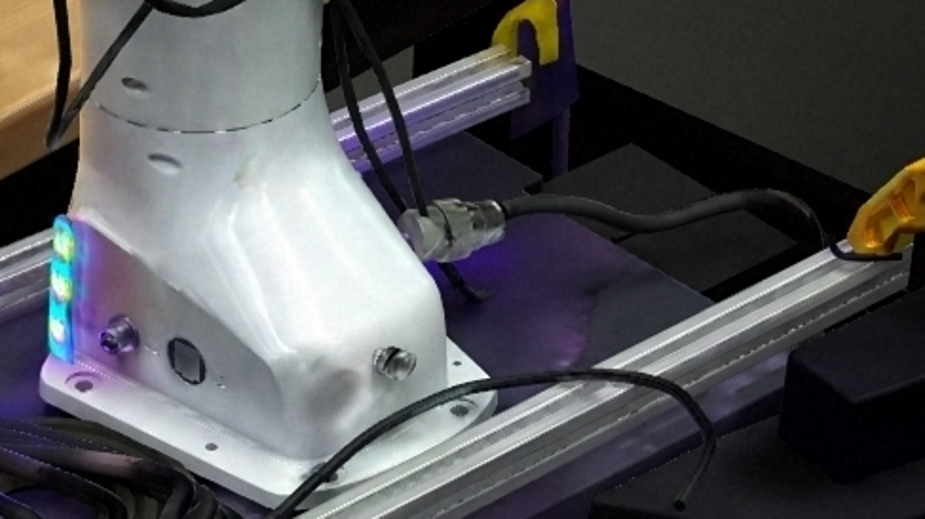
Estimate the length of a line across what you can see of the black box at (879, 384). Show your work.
Real size ≈ 7.0 cm
Endpoints: (856, 319), (907, 463)
Size in the image = √((907 - 856)² + (463 - 319)²) = 153 px
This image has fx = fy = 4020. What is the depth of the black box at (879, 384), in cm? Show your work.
Distance = focal length × real size / size in the image = 4020 × 7.0 / 153 = 183.9 cm
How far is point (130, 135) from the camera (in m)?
1.795
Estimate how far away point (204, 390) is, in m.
1.823
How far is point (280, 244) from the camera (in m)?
1.795
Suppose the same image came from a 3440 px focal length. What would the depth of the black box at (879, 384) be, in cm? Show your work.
Distance = focal length × real size / size in the image = 3440 × 7.0 / 153 = 157.4 cm
